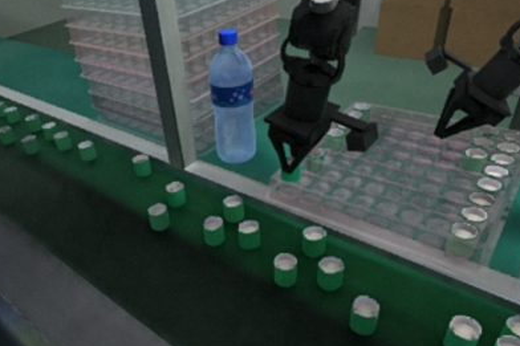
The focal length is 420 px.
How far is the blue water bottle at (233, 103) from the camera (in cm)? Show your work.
Physical size ≈ 7.0 cm
Opposite edges: (212, 105), (253, 102)
Size in the image = √((253 - 212)² + (105 - 102)²) = 41 px
Distance from the camera = focal length × physical size / size in the image = 420 × 7.0 / 41 = 71.7 cm
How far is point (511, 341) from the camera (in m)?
0.43
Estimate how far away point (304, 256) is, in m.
0.60
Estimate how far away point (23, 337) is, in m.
0.54
